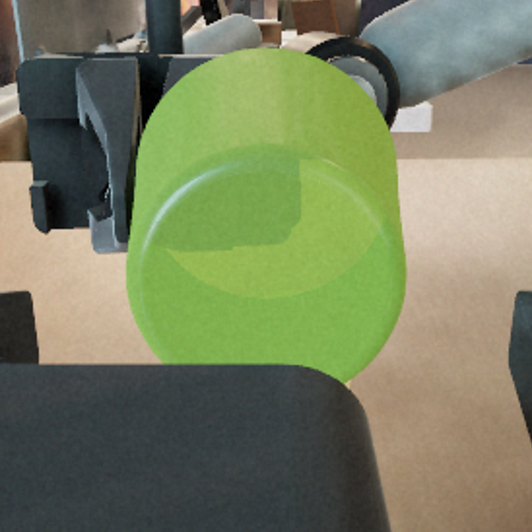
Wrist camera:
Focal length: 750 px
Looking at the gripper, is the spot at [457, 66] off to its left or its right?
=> right
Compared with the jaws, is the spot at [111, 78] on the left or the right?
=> left
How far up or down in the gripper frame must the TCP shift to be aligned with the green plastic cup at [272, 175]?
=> up: 2.3 centimetres
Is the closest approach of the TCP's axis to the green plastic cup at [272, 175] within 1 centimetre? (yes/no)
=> no
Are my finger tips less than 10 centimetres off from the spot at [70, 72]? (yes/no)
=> no
